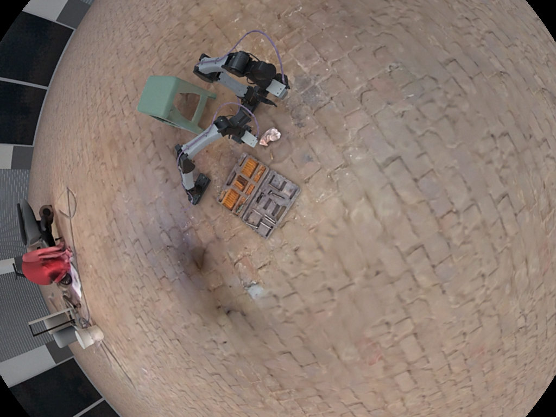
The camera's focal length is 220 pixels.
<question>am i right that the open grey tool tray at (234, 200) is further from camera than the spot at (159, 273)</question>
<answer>no</answer>
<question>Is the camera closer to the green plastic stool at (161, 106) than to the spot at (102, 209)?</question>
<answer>yes</answer>
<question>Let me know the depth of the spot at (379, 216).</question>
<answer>approx. 104.1 centimeters</answer>
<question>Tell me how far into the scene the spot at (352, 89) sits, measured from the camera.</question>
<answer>approx. 103.1 centimeters</answer>
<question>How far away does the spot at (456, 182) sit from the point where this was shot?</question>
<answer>approx. 89.3 centimeters</answer>
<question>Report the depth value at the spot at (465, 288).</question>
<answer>approx. 88.9 centimeters</answer>
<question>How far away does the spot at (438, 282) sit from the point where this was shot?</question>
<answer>approx. 94.6 centimeters</answer>
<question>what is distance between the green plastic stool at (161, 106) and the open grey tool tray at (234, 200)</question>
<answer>approx. 67.9 centimeters</answer>
